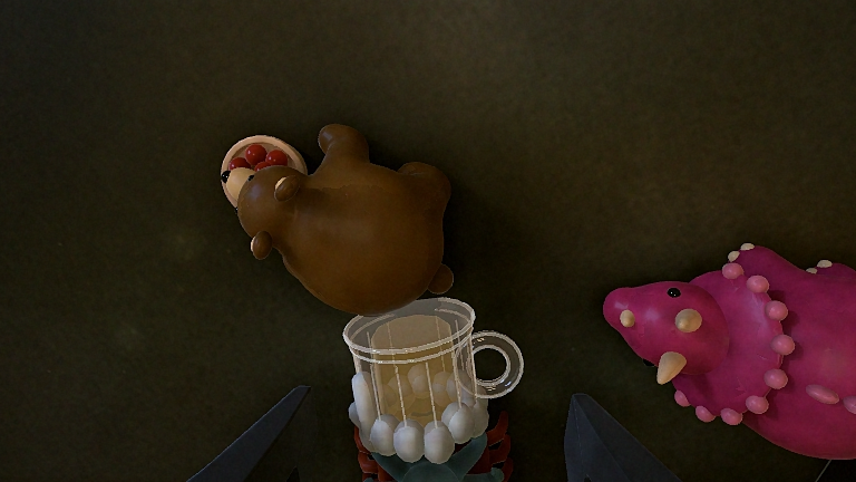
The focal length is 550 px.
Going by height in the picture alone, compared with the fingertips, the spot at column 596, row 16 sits higher.
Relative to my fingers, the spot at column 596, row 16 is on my right.
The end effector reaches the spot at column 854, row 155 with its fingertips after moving 3.1 inches to the right, 1.8 inches up and 0.9 inches forward.
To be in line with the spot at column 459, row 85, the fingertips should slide 0.1 inches to the right.
